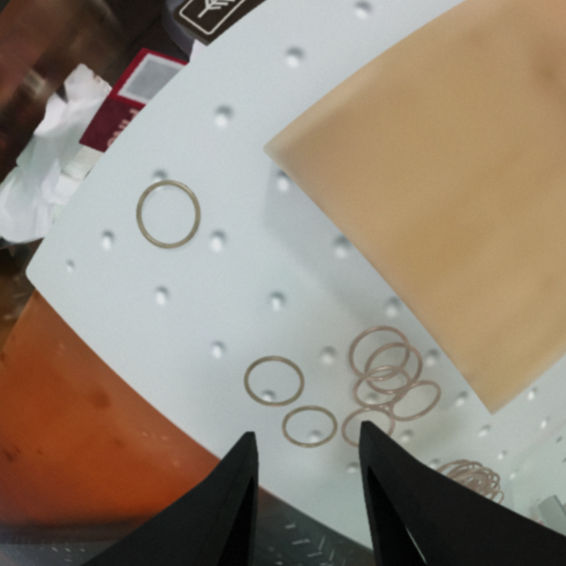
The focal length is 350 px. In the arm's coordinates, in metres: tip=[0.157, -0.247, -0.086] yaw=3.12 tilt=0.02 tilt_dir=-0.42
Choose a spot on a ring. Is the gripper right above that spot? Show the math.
Ring: pixel (176, 244)
Spot straight below the gripper: (307, 418)
Error right in the image ≈ -0.036 m
Error up in the image ≈ 0.064 m
Image right, in the arm's axes = (cos(yaw), sin(yaw)) = (cos(3.12), sin(3.12)) = (-1.000, 0.022)
Image up, in the arm's axes = (-sin(yaw), cos(yaw)) = (-0.022, -1.000)
Move = error right × image right + error up × image up = -0.036 × (-1.000, 0.022) + 0.064 × (-0.022, -1.000) = (0.035, -0.065) m
New position = tip + move = (0.157, -0.247) + (0.035, -0.065) = (0.192, -0.312) m
Distance to move = √(0.035² + (-0.065)²) = 0.074 m
Lined up (within 0.02 m)? 0.074 ≥ 0.02, so no
